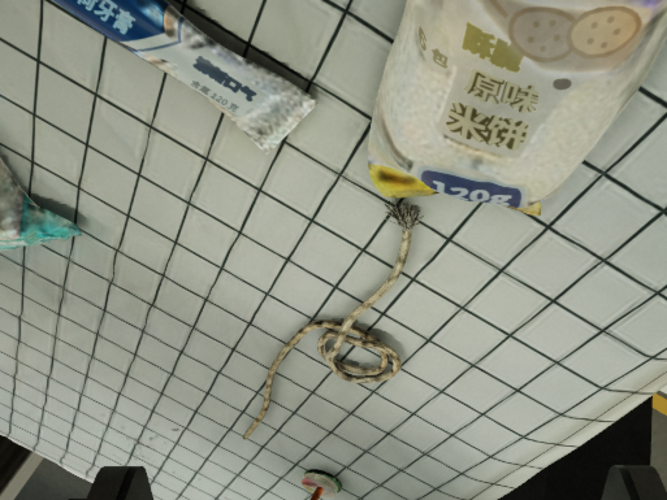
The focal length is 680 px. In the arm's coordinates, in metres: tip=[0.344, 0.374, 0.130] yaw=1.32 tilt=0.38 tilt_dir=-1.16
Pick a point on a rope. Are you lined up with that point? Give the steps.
Rope: at (340, 338)
Where the gripper would land: (524, 28)
Error right in the picture ≈ -0.095 m
Error up in the picture ≈ -0.269 m
Picture right, in the arm's axes = (cos(yaw), sin(yaw)) = (cos(1.32), sin(1.32)) = (0.248, 0.969)
Picture up, in the arm's axes = (-sin(yaw), cos(yaw)) = (-0.969, 0.248)
Move = error right × picture right + error up × picture up = -0.095 × (0.248, 0.969) + (-0.269) × (-0.969, 0.248) = (0.237, -0.159) m
Target = tip + move = (0.344, 0.374) + (0.237, -0.159) = (0.581, 0.215) m
Distance to move = √(0.237² + (-0.159)²) = 0.285 m
Lined up (within 0.02 m)? 0.285 ≥ 0.02, so no
